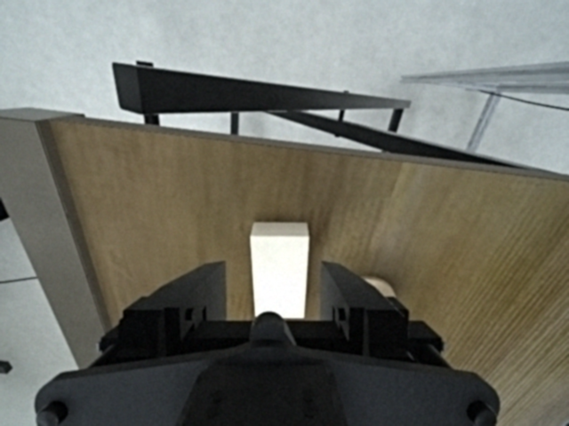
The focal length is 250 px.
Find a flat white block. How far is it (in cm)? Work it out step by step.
Pixel: (276, 241)
Opposite edges: (252, 270), (306, 270)
Size in the image = 306 − 252 = 54 px
Real size ≈ 3.0 cm
Depth = focal length × real size / size in the image = 250 × 3.0 / 54 = 13.9 cm
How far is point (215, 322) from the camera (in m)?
0.081
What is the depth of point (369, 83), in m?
0.743
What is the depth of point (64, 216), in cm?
13.1
